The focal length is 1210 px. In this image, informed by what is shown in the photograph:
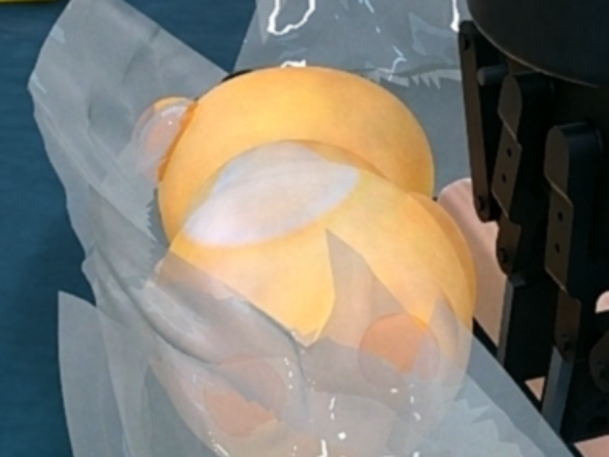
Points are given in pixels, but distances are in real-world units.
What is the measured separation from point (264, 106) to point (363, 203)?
8.9 centimetres

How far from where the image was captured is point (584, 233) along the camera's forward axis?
296 millimetres

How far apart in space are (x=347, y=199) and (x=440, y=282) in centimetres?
3.6

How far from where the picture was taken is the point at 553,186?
0.299m

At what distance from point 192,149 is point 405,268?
12.5cm

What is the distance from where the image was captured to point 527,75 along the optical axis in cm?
30.7

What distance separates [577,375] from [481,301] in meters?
0.127

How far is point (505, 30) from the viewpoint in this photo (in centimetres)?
26.8

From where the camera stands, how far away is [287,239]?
0.337 meters

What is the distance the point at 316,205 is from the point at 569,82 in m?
0.083

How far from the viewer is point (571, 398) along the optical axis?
0.334 m

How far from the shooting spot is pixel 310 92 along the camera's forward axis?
42.9cm

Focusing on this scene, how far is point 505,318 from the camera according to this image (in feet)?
1.178

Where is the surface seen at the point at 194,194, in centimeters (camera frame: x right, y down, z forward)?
(-3.8, -1.2, 42.3)

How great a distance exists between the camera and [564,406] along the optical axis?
0.339 metres

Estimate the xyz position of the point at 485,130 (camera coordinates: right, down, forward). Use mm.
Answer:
(52, -28, 351)

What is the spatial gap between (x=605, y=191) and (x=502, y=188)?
0.047m

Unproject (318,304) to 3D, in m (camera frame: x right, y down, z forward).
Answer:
(0.004, 0.021, 0.327)
